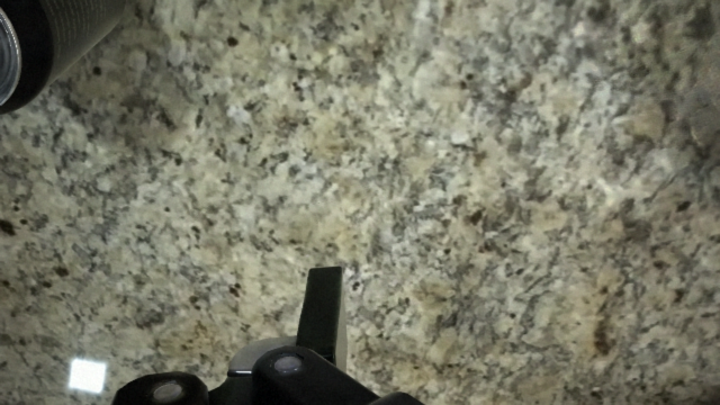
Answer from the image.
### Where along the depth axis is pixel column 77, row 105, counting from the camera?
38.9 cm

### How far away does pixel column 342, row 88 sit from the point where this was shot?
38.4 cm

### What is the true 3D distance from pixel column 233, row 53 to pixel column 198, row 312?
17.4 cm

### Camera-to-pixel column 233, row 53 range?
37.5 cm

